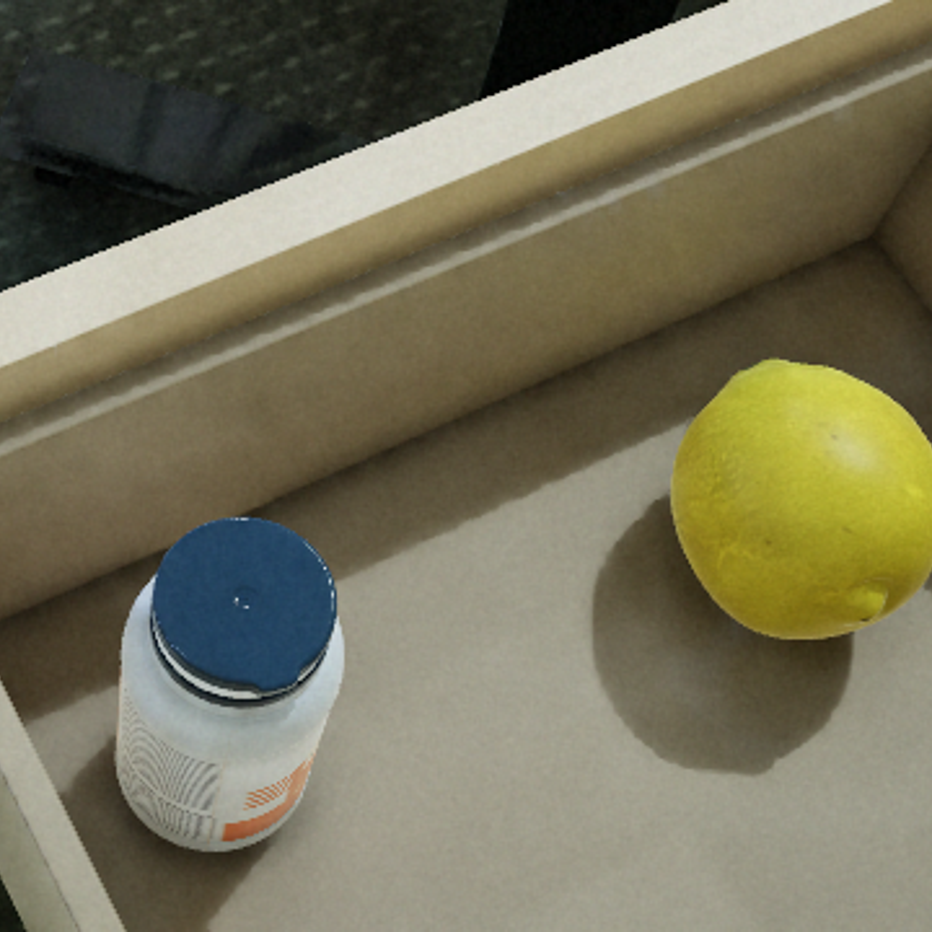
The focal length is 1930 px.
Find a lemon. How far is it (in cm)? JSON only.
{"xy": [860, 503], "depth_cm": 47.8}
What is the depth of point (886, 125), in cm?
52.7
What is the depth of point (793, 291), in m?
0.585
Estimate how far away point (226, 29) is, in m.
1.303
